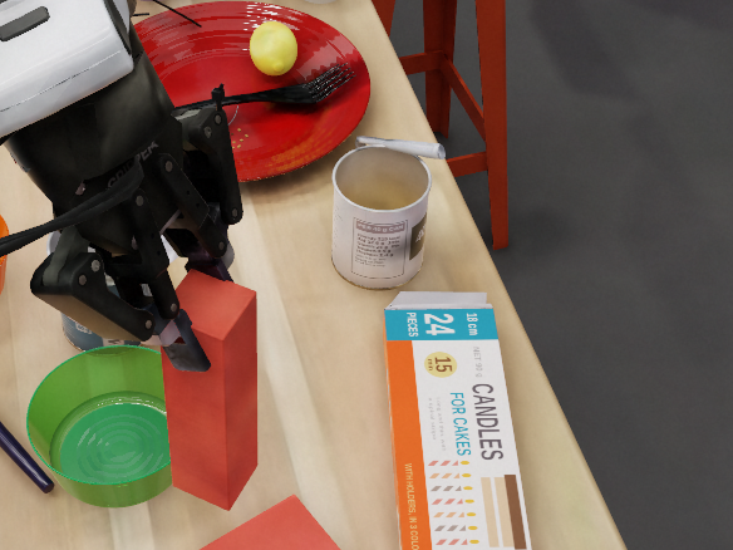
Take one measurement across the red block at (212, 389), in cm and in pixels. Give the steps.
Real span ≈ 5.1 cm
Edges: (164, 390), (257, 389)
Span in the image = √((257 − 164)² + (390 − 389)²) = 93 px
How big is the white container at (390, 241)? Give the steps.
Real span ≈ 11.9 cm
Edges: (375, 289), (391, 139)
Span in the image = √((391 − 375)² + (289 − 139)²) = 151 px
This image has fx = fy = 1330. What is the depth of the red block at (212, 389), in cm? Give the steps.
Distance from the camera = focal length × real span ÷ span in the image = 1330 × 5.1 ÷ 93 = 72.9 cm
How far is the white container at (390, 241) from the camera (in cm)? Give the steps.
Distance from the camera = focal length × real span ÷ span in the image = 1330 × 11.9 ÷ 151 = 104.8 cm
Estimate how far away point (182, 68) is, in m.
1.26
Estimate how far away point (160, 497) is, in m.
0.92
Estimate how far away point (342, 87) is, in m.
1.21
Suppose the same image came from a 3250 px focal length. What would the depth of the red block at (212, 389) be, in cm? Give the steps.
Distance from the camera = focal length × real span ÷ span in the image = 3250 × 5.1 ÷ 93 = 178.2 cm
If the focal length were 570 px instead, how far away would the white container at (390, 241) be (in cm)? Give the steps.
Distance from the camera = focal length × real span ÷ span in the image = 570 × 11.9 ÷ 151 = 44.9 cm
